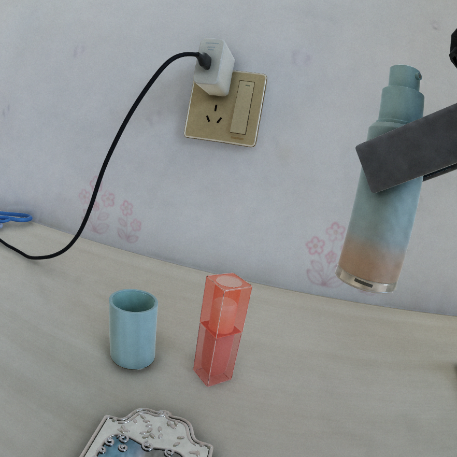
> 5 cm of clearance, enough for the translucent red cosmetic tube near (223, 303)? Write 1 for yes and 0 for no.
1
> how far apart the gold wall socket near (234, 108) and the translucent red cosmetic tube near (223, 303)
23.3 cm
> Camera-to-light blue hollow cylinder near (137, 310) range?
19.1 cm
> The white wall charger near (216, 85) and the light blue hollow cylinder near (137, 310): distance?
21.9 cm
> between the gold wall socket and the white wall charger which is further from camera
the gold wall socket
